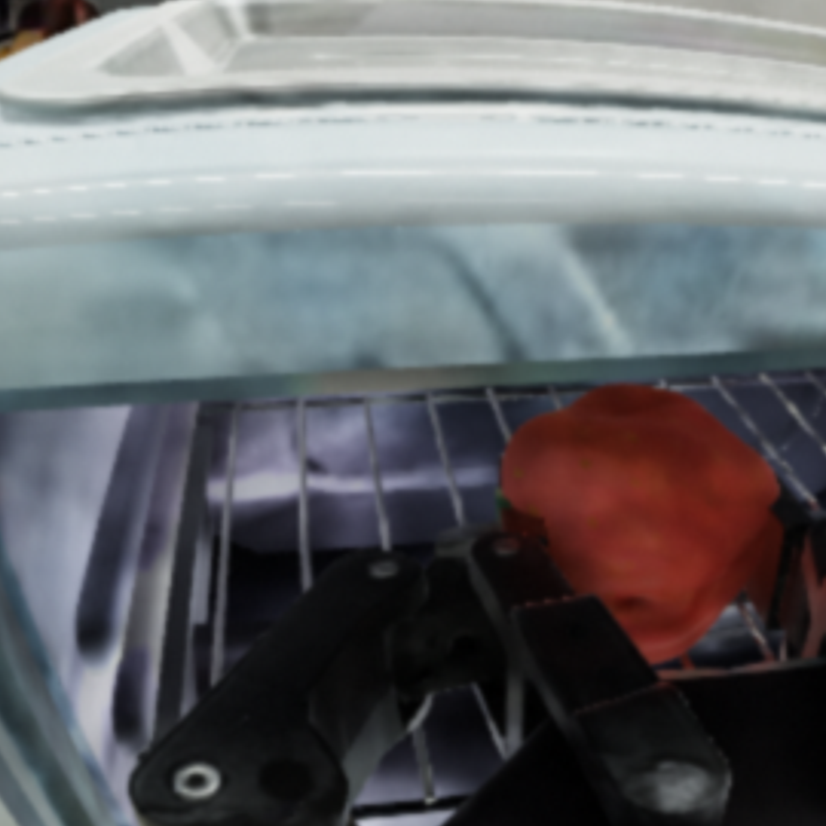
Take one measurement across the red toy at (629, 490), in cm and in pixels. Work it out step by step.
True span ≈ 4.8 cm
Endpoints: (545, 413), (740, 591)
Span in the image = √((740 − 545)² + (591 − 413)²) = 264 px
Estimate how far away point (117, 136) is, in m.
0.06
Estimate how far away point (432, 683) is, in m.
0.12
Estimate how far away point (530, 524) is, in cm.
13.4
